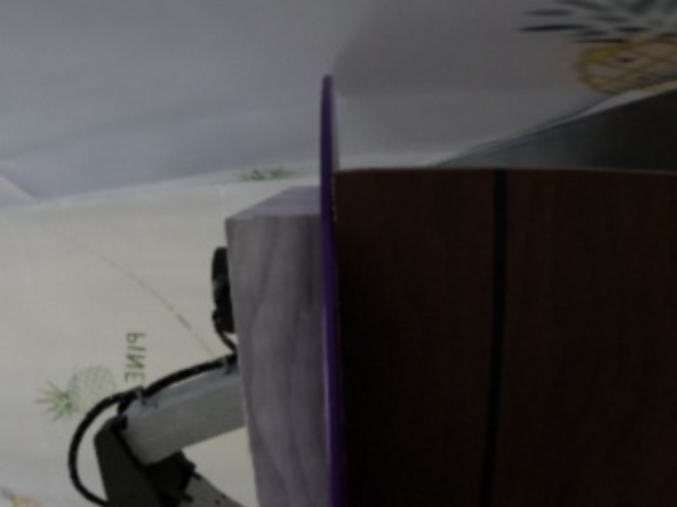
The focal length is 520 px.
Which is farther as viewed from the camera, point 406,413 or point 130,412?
point 130,412

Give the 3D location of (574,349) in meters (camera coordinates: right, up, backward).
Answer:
(0.039, -0.015, -0.079)

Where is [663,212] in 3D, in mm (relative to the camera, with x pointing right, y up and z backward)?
(54, 8, -75)

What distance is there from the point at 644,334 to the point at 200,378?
439 mm

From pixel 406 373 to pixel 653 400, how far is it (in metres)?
0.05

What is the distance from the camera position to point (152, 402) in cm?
45.5

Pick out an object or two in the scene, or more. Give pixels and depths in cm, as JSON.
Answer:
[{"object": "disc", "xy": [327, 126], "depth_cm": 9.1}]

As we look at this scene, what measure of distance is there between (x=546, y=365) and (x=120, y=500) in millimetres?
498

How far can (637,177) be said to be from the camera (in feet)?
0.24

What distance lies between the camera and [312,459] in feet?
0.31

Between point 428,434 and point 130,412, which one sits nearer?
point 428,434

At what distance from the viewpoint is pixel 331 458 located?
0.06 meters

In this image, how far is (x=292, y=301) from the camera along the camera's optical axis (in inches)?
3.56

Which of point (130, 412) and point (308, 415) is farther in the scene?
point (130, 412)

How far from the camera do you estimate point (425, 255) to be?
77 mm

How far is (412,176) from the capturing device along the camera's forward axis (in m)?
0.07

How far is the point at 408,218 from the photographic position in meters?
0.08
